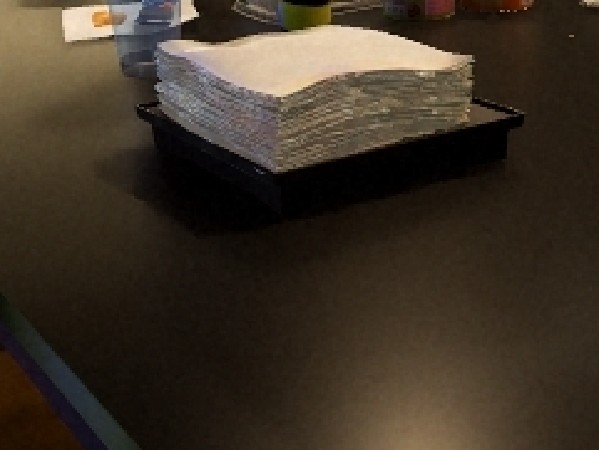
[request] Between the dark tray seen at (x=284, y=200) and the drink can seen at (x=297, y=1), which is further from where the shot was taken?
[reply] drink can
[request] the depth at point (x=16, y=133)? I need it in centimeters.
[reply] 92.3
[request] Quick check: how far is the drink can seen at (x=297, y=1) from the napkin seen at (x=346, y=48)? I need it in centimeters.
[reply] 37.0
